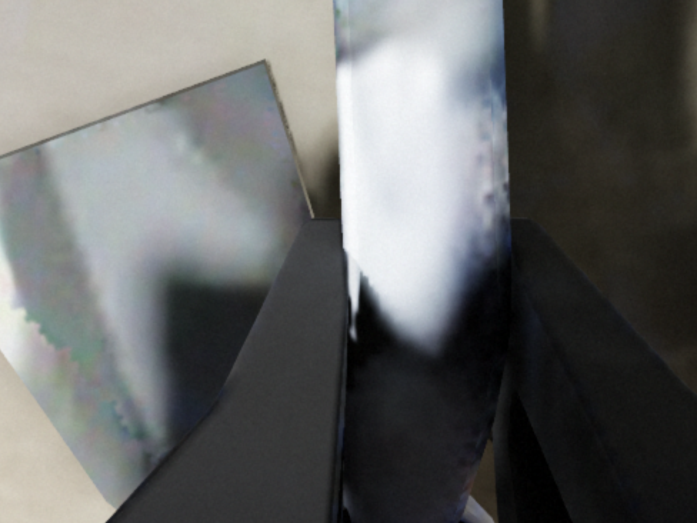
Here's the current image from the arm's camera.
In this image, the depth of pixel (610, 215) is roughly 197 mm.
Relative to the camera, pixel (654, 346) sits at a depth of 202 mm.
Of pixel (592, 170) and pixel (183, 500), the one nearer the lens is pixel (183, 500).
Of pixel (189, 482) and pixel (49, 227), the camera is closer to pixel (189, 482).
